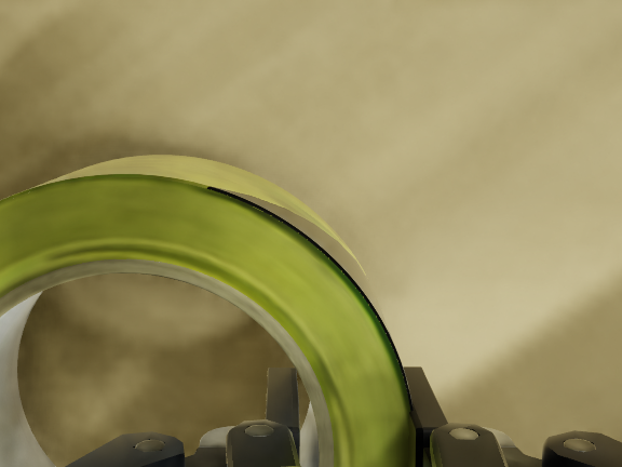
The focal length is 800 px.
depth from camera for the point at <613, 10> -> 218 millimetres
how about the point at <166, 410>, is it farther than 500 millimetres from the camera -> No
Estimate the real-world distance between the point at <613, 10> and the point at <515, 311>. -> 86 millimetres
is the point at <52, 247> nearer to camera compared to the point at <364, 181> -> Yes
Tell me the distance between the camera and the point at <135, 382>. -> 231 millimetres
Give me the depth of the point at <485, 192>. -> 225 millimetres
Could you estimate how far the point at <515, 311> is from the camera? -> 231 millimetres
